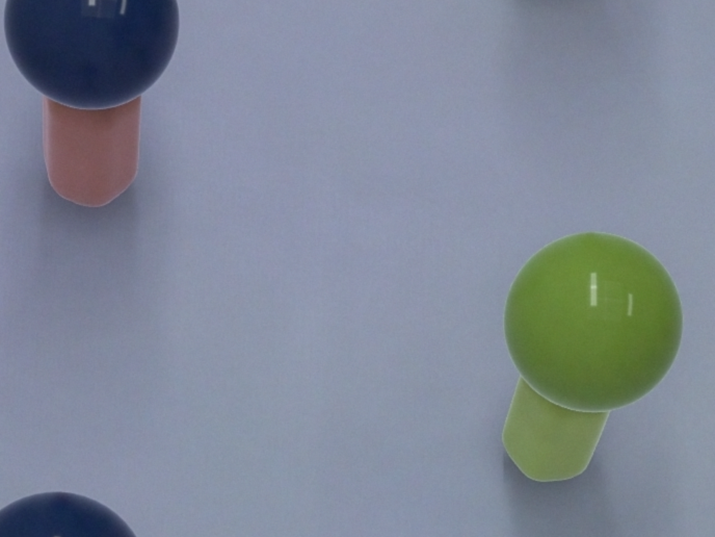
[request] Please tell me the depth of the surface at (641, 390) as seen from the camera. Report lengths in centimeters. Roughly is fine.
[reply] Depth: 64 centimetres.
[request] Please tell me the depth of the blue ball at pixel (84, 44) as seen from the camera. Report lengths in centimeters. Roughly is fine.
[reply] Depth: 65 centimetres.
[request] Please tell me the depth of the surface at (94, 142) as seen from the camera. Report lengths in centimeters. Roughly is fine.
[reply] Depth: 69 centimetres.
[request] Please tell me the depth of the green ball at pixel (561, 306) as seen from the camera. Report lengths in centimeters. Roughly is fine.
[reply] Depth: 64 centimetres.
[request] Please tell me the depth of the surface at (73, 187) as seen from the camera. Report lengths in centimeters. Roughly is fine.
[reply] Depth: 72 centimetres.
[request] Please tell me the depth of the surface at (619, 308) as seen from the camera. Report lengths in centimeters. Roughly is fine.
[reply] Depth: 63 centimetres.
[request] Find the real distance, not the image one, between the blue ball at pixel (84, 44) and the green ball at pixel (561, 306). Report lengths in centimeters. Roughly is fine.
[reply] It's about 11 centimetres.
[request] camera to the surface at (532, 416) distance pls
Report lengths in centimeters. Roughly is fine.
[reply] That's 68 centimetres.
